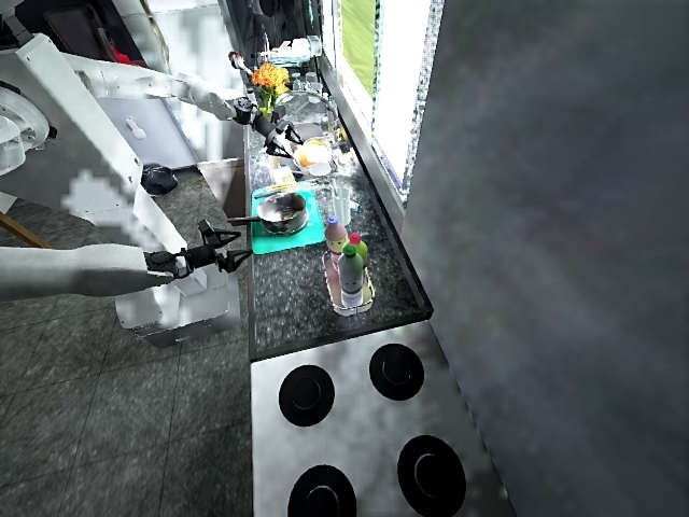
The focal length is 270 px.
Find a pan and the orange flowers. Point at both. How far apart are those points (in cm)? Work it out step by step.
Pan: pixel (276, 209), depth ~ 114.7 cm
Orange flowers: pixel (265, 87), depth ~ 154.8 cm
Difference across the image ~ 78.9 cm
Depth difference = 154.8 - 114.7 = 40.1 cm
Straight-line distance = sqrt(difference across the image**2 + depth difference**2) = sqrt(78.9**2 + 40.1**2) = 88.5 cm
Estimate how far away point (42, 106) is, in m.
0.726
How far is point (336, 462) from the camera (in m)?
0.630
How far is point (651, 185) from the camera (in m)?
0.247
